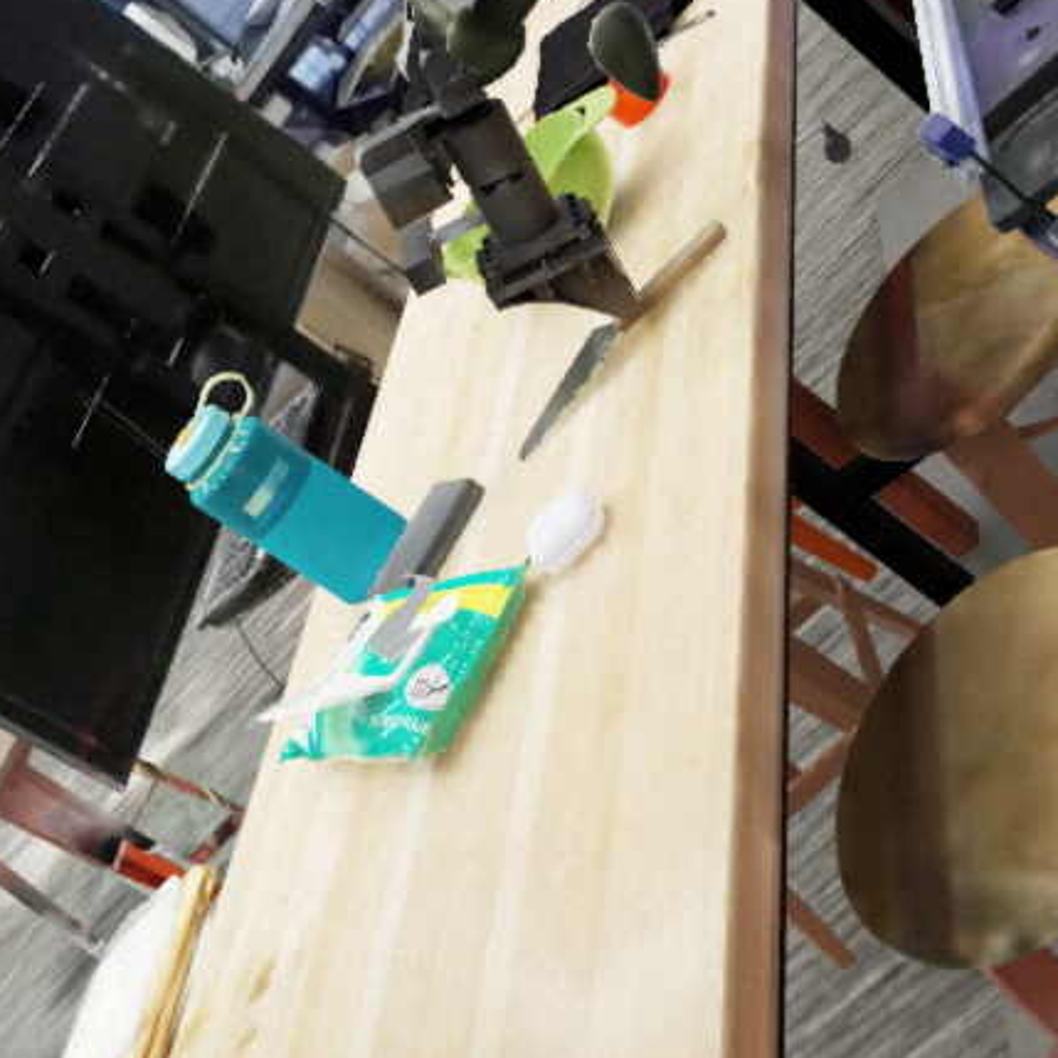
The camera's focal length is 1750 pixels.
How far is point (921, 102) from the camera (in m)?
1.999
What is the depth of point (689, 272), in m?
1.414
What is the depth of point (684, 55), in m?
1.775
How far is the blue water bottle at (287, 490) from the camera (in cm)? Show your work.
Physical size ≈ 9.0 cm
Opposite edges: (246, 538), (315, 459)
Size in pixels = √((315 - 246)² + (538 - 459)²) = 105 px
Distance from the camera = focal length · physical size / size in pixels = 1750 · 9.0 / 105 = 150.0 cm
